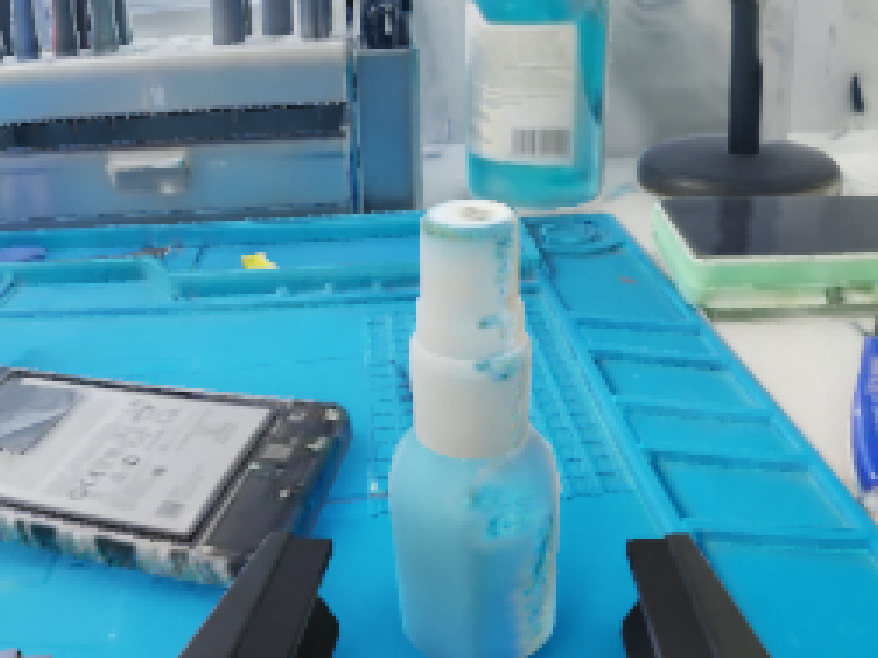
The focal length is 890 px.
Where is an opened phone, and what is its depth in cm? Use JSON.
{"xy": [159, 446], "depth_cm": 21.9}
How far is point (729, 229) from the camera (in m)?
0.340
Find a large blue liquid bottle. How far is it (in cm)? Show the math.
Pixel: (543, 68)
Opposite edges: (466, 68), (607, 68)
Apparent size = 607 - 466 = 141 px
Real size ≈ 7.0 cm
Depth = focal length * real size / apparent size = 890 * 7.0 / 141 = 44.2 cm
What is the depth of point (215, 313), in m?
0.323
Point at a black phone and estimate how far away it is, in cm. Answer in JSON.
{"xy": [858, 229], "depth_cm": 33.9}
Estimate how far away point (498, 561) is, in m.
0.147
